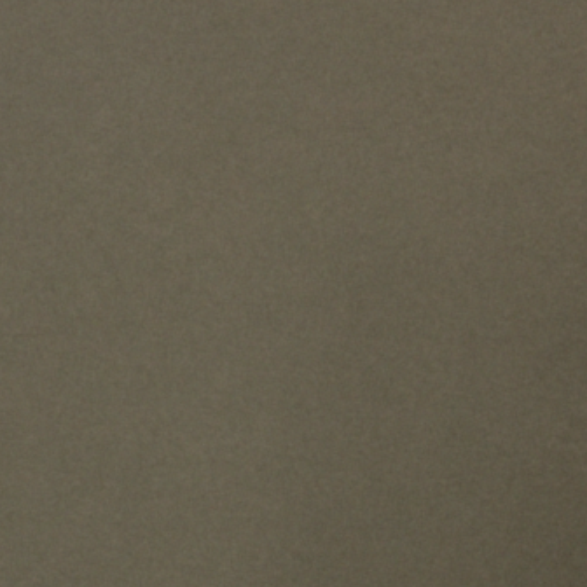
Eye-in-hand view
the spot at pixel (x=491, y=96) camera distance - 36.1 cm.
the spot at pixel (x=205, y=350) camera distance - 40.1 cm.
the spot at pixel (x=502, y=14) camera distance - 34.9 cm.
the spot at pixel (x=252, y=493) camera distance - 43.2 cm.
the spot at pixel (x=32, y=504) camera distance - 43.2 cm.
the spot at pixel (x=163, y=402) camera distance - 41.1 cm.
